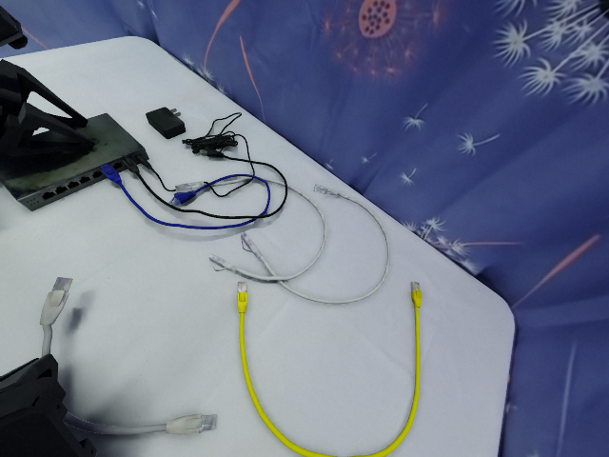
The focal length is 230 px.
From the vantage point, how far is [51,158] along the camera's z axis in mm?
315

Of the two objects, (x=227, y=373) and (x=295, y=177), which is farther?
(x=295, y=177)

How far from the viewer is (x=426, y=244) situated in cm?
42.5

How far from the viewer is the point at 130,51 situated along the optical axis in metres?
0.509

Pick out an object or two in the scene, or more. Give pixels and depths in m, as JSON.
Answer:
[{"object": "gray network cable", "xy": [151, 428], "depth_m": 0.211}, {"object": "yellow network cable", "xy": [281, 438], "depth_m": 0.239}, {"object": "black power adapter", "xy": [166, 124], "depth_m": 0.399}, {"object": "yellow lead plug", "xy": [243, 301], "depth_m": 0.292}, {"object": "off-white lead plug", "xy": [180, 424], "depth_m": 0.219}]

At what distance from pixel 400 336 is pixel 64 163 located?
20.51 inches

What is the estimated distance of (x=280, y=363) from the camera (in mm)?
278

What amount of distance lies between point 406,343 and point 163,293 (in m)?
0.330

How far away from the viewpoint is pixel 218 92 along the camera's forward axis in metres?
0.507

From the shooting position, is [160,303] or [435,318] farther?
[435,318]

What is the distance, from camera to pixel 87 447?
0.497ft

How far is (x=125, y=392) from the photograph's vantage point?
0.234 metres

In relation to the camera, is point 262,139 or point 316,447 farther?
point 262,139

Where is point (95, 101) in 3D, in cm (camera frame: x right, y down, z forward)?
(-37.4, -22.8, 41.6)

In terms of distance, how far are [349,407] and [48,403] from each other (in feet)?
0.875

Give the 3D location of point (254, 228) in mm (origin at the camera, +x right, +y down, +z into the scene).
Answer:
(-78, -1, 361)

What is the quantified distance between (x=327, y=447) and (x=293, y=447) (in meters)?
0.039

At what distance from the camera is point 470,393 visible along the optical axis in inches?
12.22
